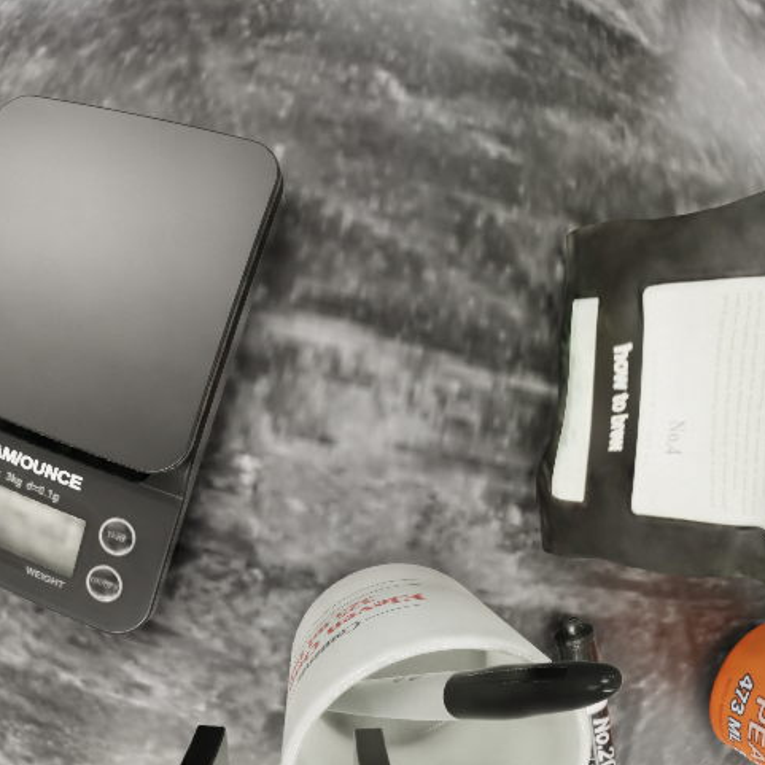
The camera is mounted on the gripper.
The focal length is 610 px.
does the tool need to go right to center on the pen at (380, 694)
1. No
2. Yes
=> 2
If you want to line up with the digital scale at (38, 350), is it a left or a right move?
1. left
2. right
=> 1
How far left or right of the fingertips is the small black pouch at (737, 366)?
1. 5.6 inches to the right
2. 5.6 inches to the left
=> 1
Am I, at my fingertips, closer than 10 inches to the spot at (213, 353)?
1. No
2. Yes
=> 2
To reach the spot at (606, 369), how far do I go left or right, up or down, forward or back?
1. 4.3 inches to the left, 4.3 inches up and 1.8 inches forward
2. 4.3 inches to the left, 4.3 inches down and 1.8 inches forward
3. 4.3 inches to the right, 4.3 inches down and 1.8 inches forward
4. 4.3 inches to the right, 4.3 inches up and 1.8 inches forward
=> 4
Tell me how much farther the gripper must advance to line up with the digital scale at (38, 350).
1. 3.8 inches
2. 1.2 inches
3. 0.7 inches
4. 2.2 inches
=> 4
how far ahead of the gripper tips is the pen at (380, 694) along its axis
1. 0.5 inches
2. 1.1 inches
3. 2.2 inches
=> 2
